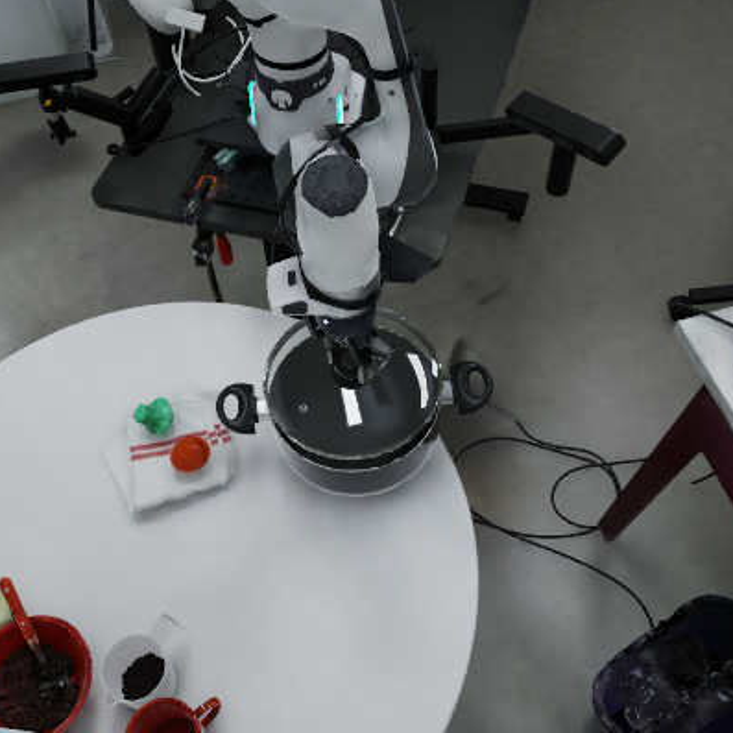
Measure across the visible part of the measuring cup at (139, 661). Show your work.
True span ≈ 8.6 cm
Endpoints: (105, 655), (173, 668)
Span in the image = √((173 − 105)² + (668 − 655)²) = 69 px
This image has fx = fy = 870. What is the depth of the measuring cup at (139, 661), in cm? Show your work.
Distance from the camera = focal length × true span ÷ span in the image = 870 × 8.6 ÷ 69 = 108.4 cm
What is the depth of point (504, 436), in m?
2.097
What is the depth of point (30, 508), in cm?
127.9
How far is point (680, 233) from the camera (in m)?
2.386
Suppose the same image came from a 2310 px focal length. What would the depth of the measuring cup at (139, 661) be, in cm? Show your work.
Distance from the camera = focal length × true span ÷ span in the image = 2310 × 8.6 ÷ 69 = 287.9 cm
